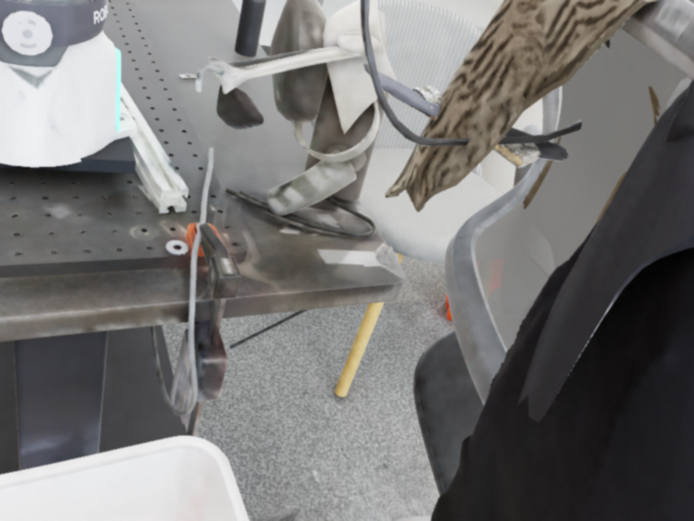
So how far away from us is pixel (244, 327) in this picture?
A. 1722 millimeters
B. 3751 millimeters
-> A.
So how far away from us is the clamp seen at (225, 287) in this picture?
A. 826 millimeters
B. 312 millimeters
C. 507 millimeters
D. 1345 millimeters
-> C.
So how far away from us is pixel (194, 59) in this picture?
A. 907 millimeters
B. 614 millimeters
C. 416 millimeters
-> A.
